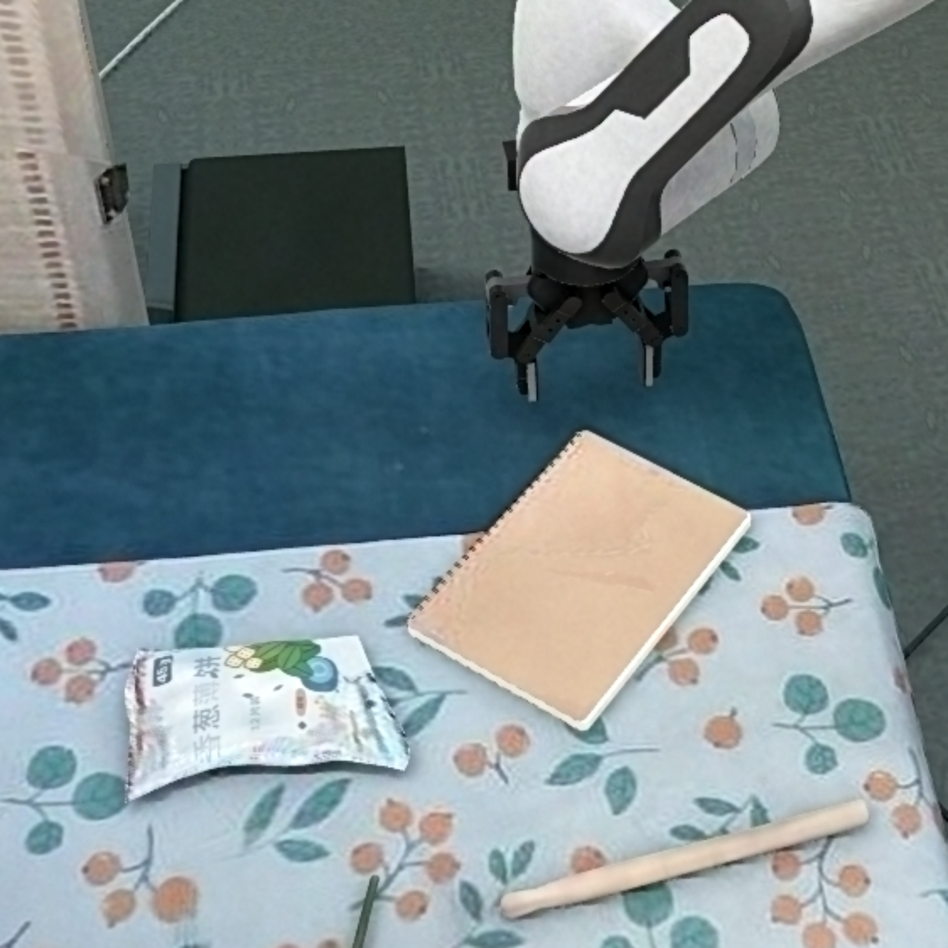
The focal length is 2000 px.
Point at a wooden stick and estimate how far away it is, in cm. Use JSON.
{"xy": [818, 827], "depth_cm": 124.9}
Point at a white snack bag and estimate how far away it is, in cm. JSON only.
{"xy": [307, 690], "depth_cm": 127.3}
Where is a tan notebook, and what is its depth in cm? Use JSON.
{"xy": [515, 606], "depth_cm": 135.8}
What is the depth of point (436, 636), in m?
1.335
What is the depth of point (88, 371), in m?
1.500
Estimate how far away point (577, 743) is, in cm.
129.7
